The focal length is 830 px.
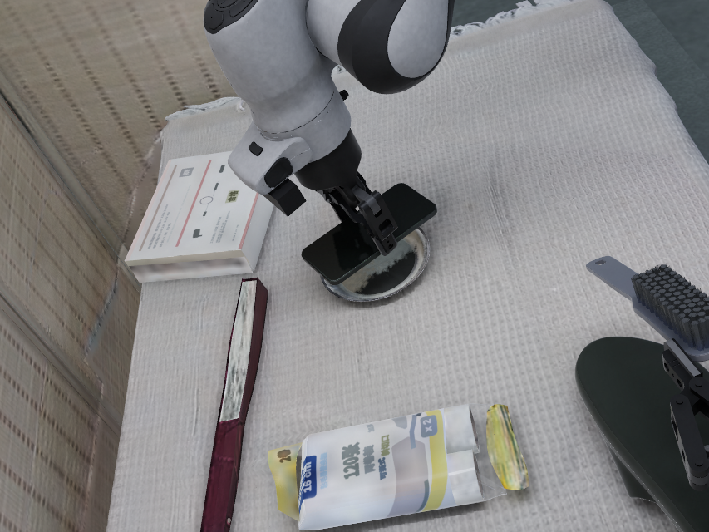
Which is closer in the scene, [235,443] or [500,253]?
[235,443]

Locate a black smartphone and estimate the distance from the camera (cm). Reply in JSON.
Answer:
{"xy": [342, 258], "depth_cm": 95.1}

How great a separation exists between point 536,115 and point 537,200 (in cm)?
16.5

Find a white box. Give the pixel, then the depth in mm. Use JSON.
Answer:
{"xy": [221, 218], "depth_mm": 1095}

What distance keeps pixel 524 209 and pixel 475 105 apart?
23.3 cm

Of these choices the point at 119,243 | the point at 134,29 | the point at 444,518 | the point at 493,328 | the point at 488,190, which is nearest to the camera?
the point at 444,518

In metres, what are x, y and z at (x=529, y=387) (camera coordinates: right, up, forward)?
(0.174, -0.122, 0.839)

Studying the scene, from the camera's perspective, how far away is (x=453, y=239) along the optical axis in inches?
39.77

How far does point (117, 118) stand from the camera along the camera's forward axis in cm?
149.2

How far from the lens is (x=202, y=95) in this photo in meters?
1.463

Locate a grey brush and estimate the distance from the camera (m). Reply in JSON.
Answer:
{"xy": [651, 291], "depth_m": 0.632}

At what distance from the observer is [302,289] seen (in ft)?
3.363

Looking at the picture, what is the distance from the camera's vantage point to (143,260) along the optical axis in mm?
1086

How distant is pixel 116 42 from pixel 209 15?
0.719 metres

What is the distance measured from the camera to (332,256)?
958 mm

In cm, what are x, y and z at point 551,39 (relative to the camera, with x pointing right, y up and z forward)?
(28.9, 33.2, 123.2)

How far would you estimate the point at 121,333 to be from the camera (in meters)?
1.586

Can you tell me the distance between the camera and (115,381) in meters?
1.450

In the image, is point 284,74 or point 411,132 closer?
point 284,74

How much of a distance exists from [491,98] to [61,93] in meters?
0.761
